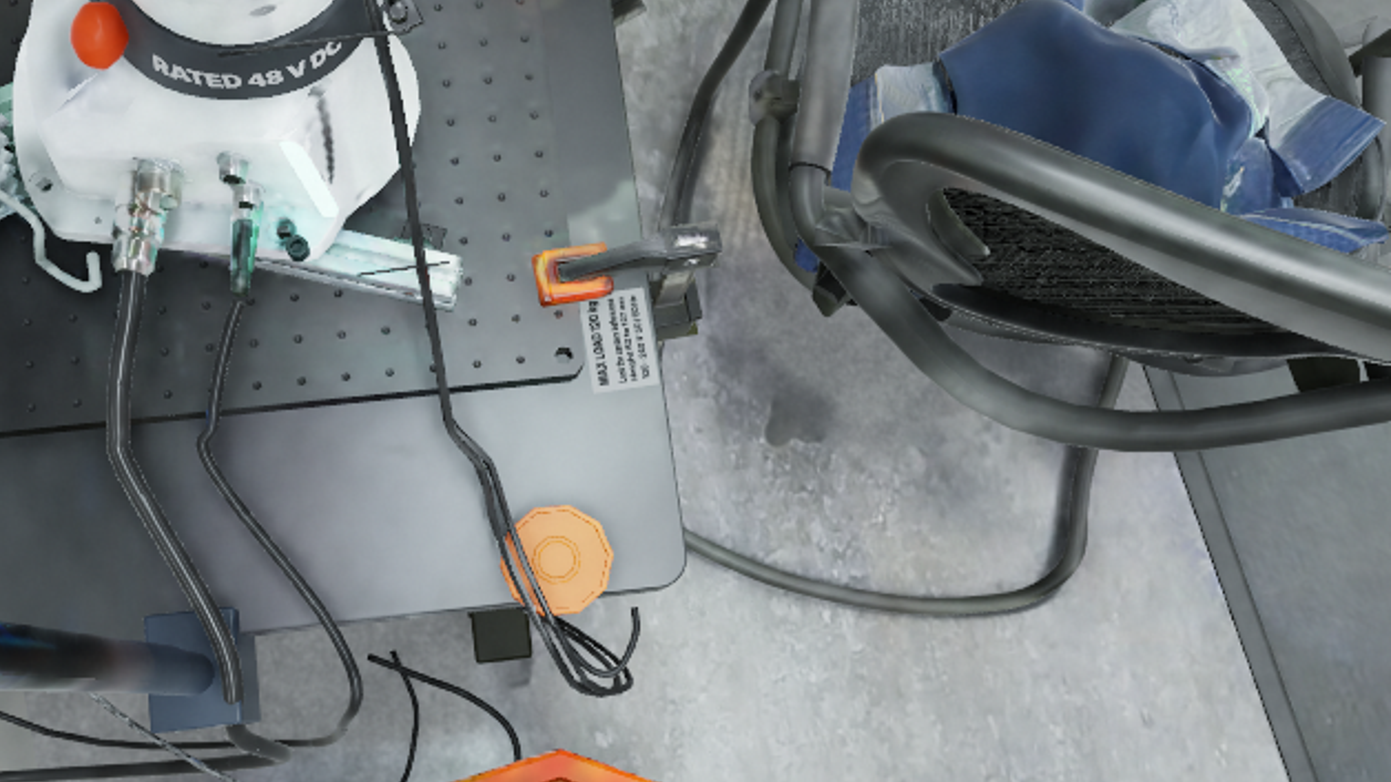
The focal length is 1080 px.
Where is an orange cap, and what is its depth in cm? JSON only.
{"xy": [548, 537], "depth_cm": 62.1}
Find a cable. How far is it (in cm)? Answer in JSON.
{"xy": [176, 559], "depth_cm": 58.0}
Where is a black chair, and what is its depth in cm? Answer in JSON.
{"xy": [1006, 273], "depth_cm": 82.0}
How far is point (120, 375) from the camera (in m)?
0.564
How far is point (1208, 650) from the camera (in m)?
1.395
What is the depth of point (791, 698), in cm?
136.2
